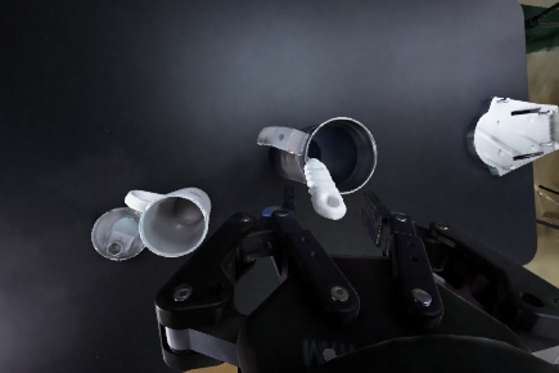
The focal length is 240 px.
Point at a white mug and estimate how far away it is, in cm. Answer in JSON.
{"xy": [177, 220], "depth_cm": 43.0}
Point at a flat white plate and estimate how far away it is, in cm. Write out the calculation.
Position in the image: (499, 140)
Opposite edges: (514, 100), (514, 169)
Size in the image = 169 - 100 = 69 px
Real size ≈ 17.0 cm
Depth = focal length * real size / size in the image = 240 * 17.0 / 69 = 59.1 cm
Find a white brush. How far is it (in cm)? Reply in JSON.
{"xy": [316, 175], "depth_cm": 19.4}
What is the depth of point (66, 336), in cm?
40.5
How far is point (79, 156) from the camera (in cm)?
39.9
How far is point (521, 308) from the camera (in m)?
0.08
